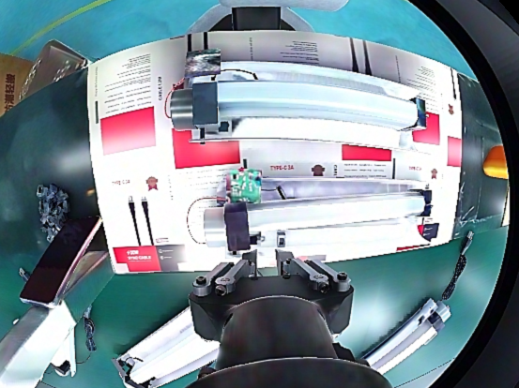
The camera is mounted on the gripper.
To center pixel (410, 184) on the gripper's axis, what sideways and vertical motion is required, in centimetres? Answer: The alignment correction needed for pixel (410, 184) in the tool frame is 23.7 centimetres to the right and 7.8 centimetres up.
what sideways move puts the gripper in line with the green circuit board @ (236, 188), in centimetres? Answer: The lateral move that lines the hand up with the green circuit board @ (236, 188) is 3.4 centimetres to the left.
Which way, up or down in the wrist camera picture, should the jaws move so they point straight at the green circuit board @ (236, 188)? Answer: In my own camera frame, to point at the green circuit board @ (236, 188) I have to go up.
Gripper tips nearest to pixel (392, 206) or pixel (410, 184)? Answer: Of pixel (392, 206) and pixel (410, 184), the one the claw is nearest to is pixel (392, 206).
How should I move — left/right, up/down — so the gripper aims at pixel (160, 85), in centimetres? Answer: In its own frame, the gripper should go toward pixel (160, 85) by 14.0 centimetres to the left and 20.7 centimetres up.
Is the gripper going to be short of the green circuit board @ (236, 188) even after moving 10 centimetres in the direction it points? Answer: no
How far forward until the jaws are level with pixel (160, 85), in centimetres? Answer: For the fingertips to be even with pixel (160, 85), the arm must advance 5.3 centimetres.
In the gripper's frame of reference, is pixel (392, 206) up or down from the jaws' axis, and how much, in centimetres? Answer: The TCP, moving up or down in the tool frame to center on pixel (392, 206), needs to go 4.5 centimetres up.
